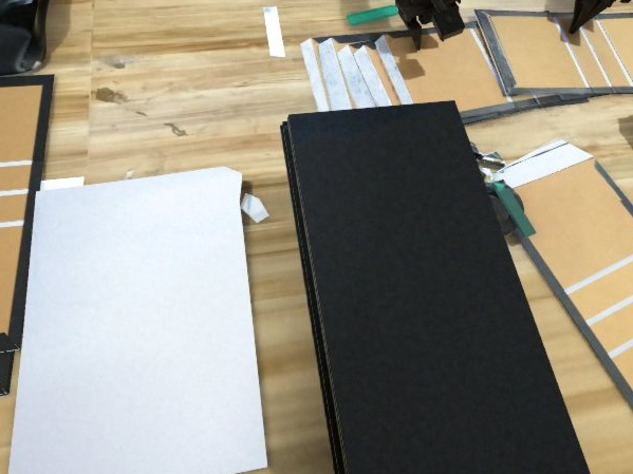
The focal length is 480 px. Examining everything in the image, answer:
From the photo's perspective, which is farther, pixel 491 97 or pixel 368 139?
pixel 491 97

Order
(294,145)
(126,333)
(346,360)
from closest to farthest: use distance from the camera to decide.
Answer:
(346,360) → (294,145) → (126,333)

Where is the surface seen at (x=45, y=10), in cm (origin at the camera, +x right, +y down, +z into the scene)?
(-49.5, -41.9, 87.9)

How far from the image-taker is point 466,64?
0.885 metres

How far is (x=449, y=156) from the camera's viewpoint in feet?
1.916

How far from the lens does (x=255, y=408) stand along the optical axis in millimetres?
629

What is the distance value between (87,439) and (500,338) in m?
0.501

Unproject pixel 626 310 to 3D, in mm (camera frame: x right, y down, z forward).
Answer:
(477, 113, 712)

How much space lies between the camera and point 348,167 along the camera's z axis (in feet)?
1.870

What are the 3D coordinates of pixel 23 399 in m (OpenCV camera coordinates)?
(-0.359, 0.199, 0.623)

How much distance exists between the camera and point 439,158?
58.2cm

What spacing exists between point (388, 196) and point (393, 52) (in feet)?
1.504

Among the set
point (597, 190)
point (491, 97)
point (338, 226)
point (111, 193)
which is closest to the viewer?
point (338, 226)

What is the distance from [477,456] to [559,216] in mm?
475

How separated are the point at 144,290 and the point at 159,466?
0.222 metres

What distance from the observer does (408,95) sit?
84.9 cm

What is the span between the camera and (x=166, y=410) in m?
0.624

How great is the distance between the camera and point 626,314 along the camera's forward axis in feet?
2.330

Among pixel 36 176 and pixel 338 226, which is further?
pixel 36 176

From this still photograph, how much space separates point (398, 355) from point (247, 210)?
36.4 cm

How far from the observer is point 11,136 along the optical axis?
2.547 feet

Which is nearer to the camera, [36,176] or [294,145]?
[294,145]

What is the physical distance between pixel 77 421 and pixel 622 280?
80.1 cm
